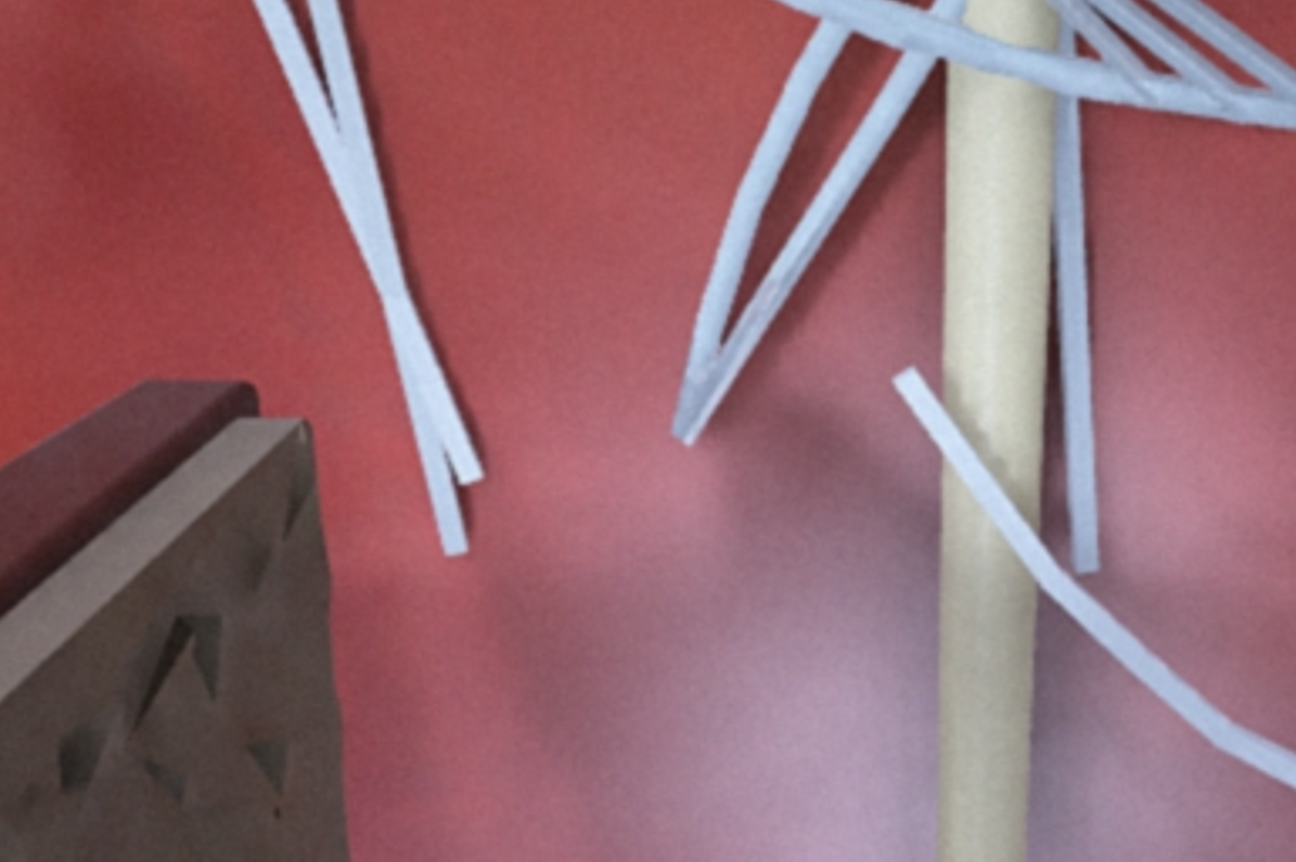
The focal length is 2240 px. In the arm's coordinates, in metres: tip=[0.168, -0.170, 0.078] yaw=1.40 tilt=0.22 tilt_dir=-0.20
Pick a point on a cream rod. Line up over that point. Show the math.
Cream rod: at (977, 742)
Spot straight below the gripper: (973, 268)
Gap right in the picture: about 0.000 m
Gap up in the picture: about -0.026 m
Picture right, in the arm's axes = (cos(yaw), sin(yaw)) = (cos(1.40), sin(1.40)) = (0.170, 0.985)
Picture up, in the arm's axes = (-sin(yaw), cos(yaw)) = (-0.985, 0.170)
Move = gap right * picture right + gap up * picture up = 0.000 * (0.170, 0.985) + (-0.026) * (-0.985, 0.170) = (0.026, -0.004) m
New position = tip + move = (0.168, -0.170) + (0.026, -0.004) = (0.194, -0.174) m
Distance to move = sqrt(0.026^2 + (-0.004)^2) = 0.026 m
Lined up to begin with (within 0.02 m)? 0.026 >= 0.02, so no
